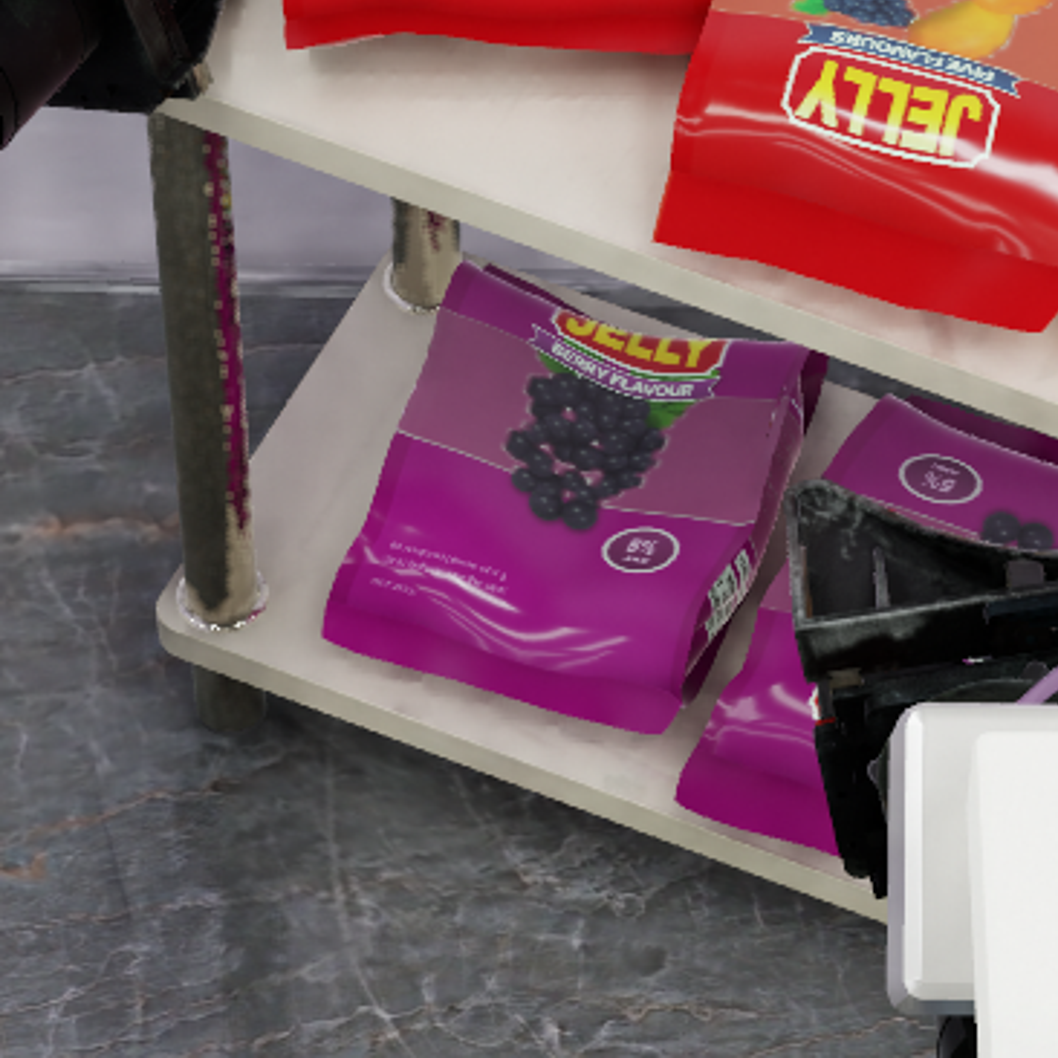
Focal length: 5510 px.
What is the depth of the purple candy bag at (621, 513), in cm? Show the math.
Physical span ≈ 13.4 cm
Endpoints: (393, 433), (759, 562)
Apparent span = √((759 − 393)² + (562 − 433)²) = 388 px
Depth = focal length × physical span ÷ apparent span = 5510 × 13.4 ÷ 388 = 190.3 cm
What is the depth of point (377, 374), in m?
1.98
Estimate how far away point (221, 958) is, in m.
1.89
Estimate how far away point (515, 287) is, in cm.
195.1
